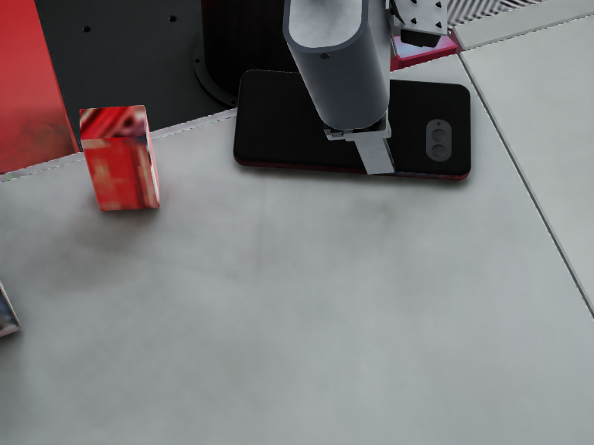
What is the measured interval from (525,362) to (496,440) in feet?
0.189

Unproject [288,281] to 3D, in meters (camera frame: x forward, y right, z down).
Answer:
(0.776, -0.006, 0.040)

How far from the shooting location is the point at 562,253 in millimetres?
795

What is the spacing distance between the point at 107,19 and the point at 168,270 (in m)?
1.023

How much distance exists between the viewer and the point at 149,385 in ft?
2.423

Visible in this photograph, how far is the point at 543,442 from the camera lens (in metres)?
0.729

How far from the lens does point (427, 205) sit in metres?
0.807

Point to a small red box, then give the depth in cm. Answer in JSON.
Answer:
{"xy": [105, 147], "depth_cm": 72.3}

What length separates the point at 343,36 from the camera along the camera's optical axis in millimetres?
627

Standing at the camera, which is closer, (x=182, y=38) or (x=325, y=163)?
(x=325, y=163)

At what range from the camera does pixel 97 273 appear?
2.539 ft

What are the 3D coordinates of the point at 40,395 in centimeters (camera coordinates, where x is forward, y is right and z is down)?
(73.3, -16.3, 11.0)

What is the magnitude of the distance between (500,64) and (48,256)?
1.186ft

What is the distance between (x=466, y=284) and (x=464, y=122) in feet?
0.406

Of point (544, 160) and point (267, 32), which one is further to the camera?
point (267, 32)

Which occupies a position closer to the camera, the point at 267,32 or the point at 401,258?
the point at 401,258

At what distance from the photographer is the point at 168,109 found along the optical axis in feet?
5.418

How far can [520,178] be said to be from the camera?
0.820m
